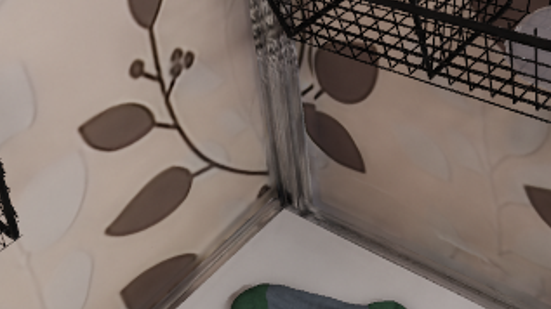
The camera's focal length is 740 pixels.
- Please identify which of the spot at (x=44, y=44) and the spot at (x=200, y=16) is nearest the camera.
A) the spot at (x=44, y=44)
B) the spot at (x=200, y=16)
- A)
- The spot at (x=92, y=219) vs the spot at (x=520, y=2), which is nearer the lens?
A) the spot at (x=520, y=2)
B) the spot at (x=92, y=219)
- A)
- Work out how far the spot at (x=132, y=136) is from the camera's viewpoint.
A) 15.5 cm
B) 67.4 cm
C) 41.3 cm
D) 25.3 cm
- B)
- Give the depth of the spot at (x=157, y=37) relative to the camera.
A) 65.4 cm
B) 431.5 cm
C) 122.7 cm
D) 230.1 cm
- A)
- camera to the spot at (x=40, y=254) distance pls
A) 63.7 cm
B) 33.4 cm
- A)
